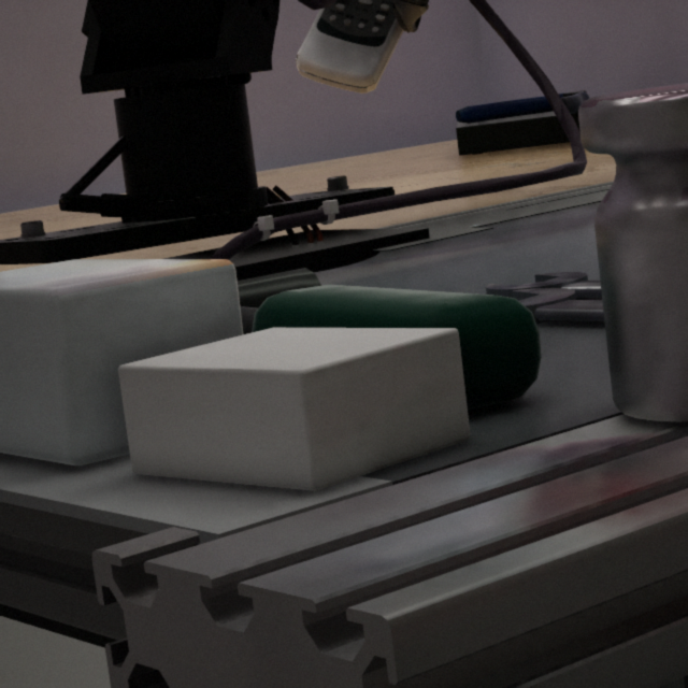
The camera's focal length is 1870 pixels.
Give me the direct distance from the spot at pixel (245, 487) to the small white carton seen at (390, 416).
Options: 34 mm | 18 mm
34 mm
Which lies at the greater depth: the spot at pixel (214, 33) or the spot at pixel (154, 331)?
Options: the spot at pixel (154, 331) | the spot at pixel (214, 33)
the spot at pixel (214, 33)
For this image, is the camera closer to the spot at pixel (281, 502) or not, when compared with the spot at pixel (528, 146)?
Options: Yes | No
Yes
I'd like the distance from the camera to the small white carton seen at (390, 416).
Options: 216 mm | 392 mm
392 mm
